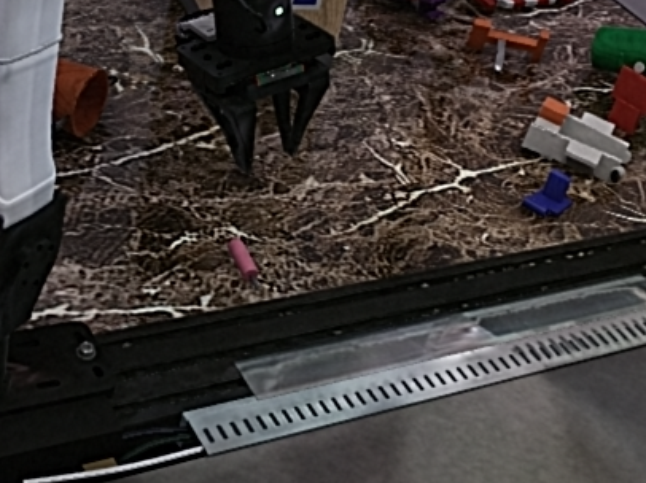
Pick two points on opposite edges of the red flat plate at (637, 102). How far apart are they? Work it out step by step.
Real span ≈ 6.2 cm
Edge pixels: (619, 128), (641, 74)
Apparent span = √((641 − 619)² + (128 − 74)²) = 58 px
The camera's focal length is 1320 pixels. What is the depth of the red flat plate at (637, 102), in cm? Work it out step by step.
Depth = focal length × real span / apparent span = 1320 × 6.2 / 58 = 141.1 cm
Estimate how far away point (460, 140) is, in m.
1.265
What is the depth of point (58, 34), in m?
0.728
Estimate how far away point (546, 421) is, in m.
0.968
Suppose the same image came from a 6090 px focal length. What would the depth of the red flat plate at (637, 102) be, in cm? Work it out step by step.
Depth = focal length × real span / apparent span = 6090 × 6.2 / 58 = 651.0 cm
